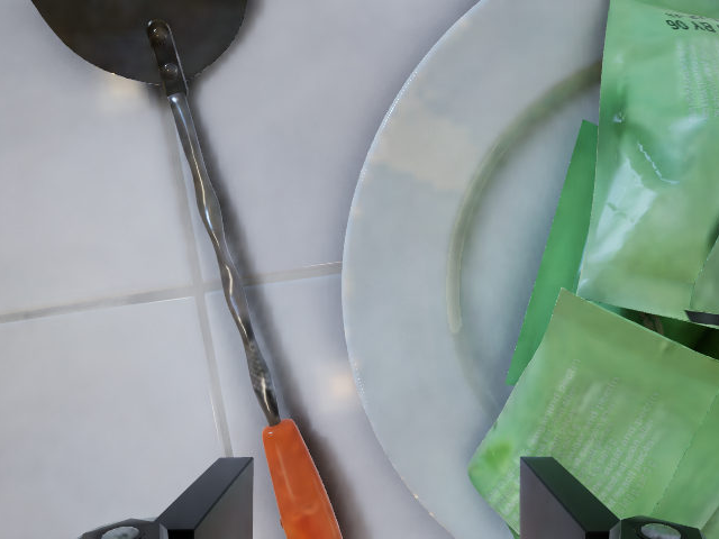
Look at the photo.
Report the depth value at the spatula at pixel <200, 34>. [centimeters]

18.4

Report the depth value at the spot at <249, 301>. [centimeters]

19.7

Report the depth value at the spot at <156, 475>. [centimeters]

20.6

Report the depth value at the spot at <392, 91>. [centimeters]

18.7

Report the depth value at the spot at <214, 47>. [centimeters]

18.6

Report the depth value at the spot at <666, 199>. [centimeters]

13.5

